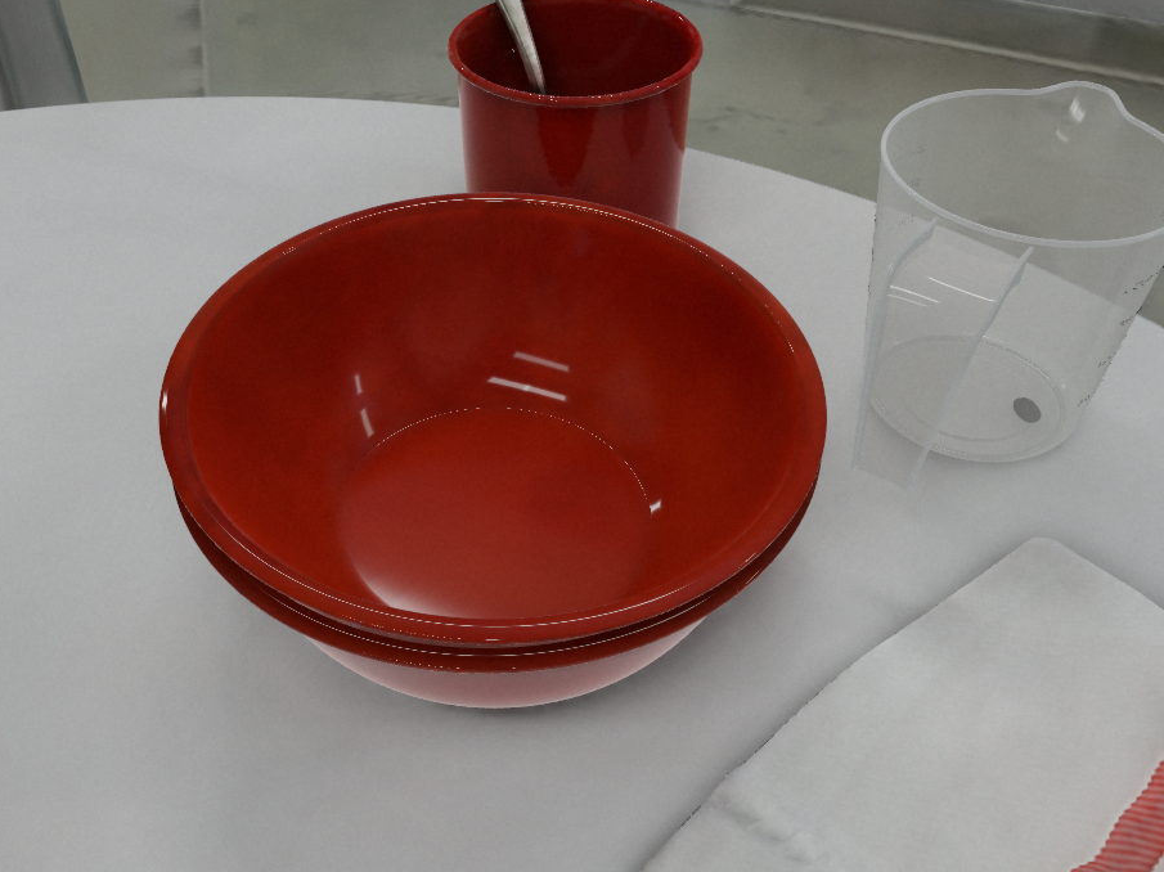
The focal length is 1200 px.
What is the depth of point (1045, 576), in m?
0.321
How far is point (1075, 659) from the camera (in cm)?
30.0
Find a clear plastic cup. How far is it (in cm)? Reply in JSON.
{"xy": [975, 344], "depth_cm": 28.5}
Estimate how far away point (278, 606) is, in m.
0.255
